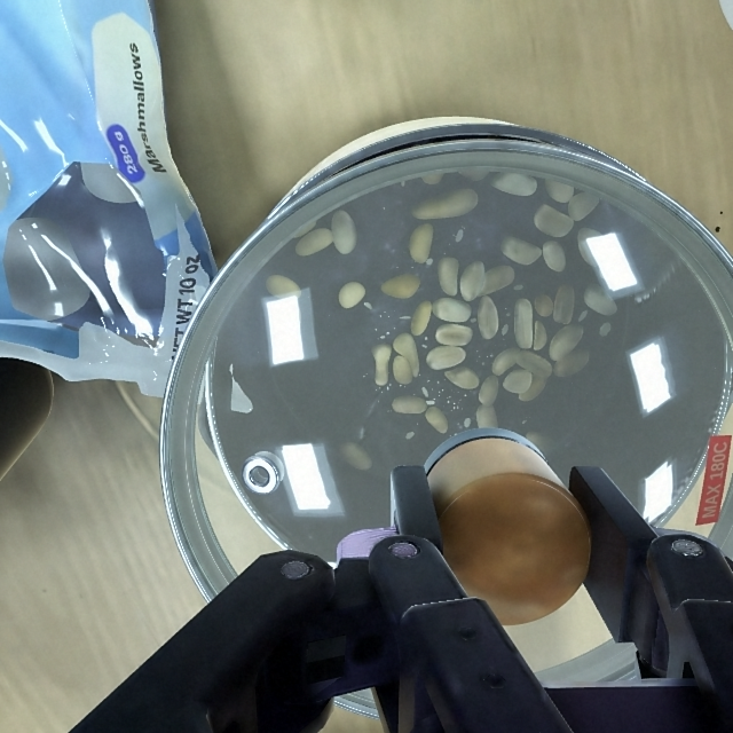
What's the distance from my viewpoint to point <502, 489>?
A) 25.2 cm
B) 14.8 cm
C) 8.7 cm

B)

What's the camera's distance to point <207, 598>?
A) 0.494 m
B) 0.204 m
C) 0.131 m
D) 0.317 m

B)

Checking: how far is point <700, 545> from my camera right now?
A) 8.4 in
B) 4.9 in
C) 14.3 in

B)

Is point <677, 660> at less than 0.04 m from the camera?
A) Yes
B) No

B)

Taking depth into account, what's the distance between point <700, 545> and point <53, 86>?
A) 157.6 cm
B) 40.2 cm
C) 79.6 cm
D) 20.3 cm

D)

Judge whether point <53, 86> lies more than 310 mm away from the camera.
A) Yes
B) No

B)

